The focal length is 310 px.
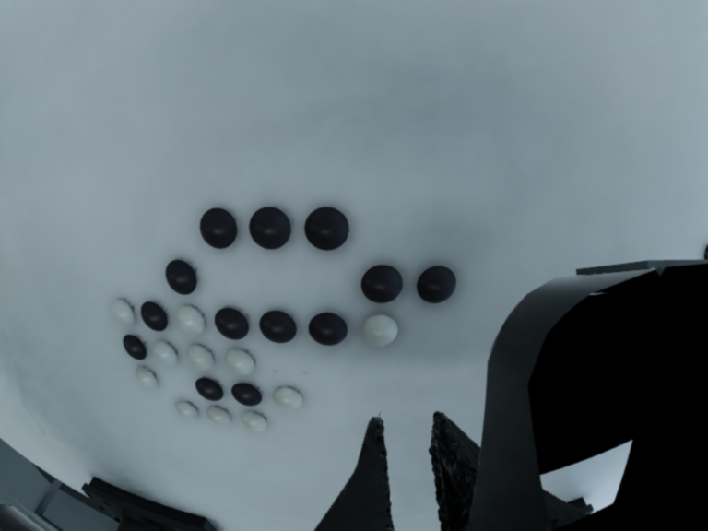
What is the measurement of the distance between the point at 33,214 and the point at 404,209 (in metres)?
0.23

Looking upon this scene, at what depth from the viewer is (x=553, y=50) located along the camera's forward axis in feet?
0.32

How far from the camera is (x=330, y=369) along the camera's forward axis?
15.5 centimetres

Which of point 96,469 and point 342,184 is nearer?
point 342,184

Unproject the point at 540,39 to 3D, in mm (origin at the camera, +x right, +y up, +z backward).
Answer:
(83, 101, -95)

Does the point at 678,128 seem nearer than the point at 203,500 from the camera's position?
Yes

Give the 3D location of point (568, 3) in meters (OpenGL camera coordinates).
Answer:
(0.103, 0.125, -0.086)

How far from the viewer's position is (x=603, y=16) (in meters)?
0.09

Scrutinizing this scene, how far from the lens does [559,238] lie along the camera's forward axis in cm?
12.8

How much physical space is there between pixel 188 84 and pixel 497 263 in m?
0.16

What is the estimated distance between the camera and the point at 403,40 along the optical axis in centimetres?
10.0

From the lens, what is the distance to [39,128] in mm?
105

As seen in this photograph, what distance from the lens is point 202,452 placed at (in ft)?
0.62

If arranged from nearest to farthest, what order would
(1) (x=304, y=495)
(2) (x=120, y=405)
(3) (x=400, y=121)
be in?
(3) (x=400, y=121)
(2) (x=120, y=405)
(1) (x=304, y=495)

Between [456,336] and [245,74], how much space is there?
0.15 metres

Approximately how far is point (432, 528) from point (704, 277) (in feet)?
1.16

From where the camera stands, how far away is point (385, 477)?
7.0cm

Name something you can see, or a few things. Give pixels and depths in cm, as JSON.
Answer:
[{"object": "black go stone", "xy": [245, 393], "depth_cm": 15.6}, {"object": "white go stone", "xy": [382, 327], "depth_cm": 13.9}]
